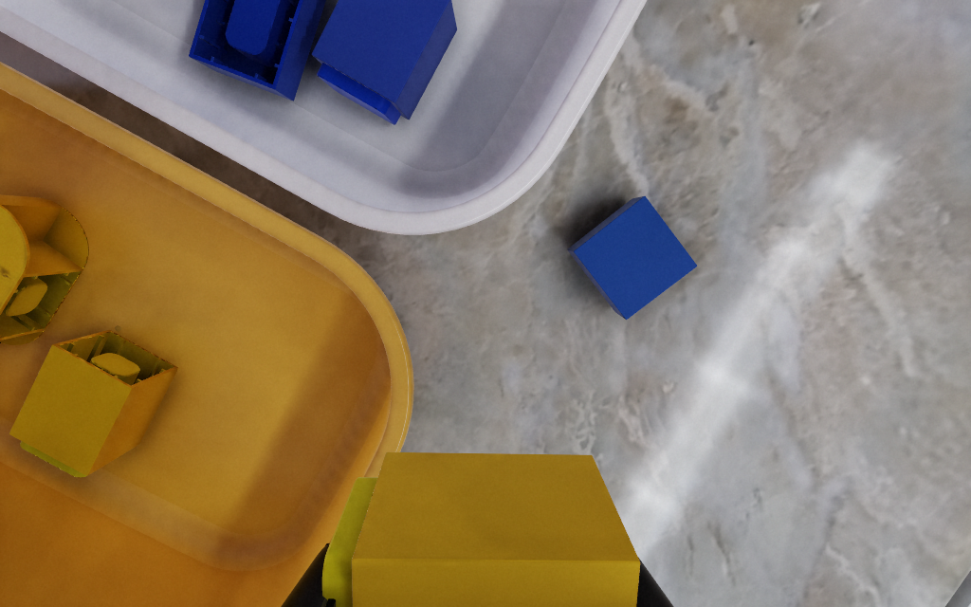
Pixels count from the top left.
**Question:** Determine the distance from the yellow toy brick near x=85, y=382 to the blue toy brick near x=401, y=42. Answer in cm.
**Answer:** roughly 16.3 centimeters

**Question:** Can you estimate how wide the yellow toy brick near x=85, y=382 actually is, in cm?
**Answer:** About 4.6 centimeters, judging by the image.

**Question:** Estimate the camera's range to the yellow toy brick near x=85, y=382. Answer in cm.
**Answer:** 20.9 centimeters.

